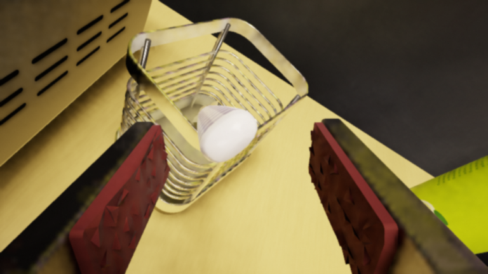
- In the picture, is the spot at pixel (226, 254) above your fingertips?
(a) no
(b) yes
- a
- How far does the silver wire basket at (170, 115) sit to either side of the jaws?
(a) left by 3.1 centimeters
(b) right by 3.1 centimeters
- a
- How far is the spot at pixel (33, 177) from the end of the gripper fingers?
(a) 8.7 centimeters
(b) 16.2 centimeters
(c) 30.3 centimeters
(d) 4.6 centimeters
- b
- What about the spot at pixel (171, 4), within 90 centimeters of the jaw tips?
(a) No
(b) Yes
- b
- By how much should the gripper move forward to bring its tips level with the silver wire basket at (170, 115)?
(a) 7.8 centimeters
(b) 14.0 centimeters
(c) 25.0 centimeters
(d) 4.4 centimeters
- d
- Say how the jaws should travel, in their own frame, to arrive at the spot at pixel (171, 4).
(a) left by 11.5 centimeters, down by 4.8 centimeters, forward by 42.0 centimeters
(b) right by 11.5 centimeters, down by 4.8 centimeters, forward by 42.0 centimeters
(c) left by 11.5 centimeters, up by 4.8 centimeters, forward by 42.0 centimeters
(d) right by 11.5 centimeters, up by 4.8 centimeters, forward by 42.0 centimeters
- c
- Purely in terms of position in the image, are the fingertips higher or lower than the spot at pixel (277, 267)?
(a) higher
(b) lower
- a
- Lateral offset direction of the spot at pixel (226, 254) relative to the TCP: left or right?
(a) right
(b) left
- b
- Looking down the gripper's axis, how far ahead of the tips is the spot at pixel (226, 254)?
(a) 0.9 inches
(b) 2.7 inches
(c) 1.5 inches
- b
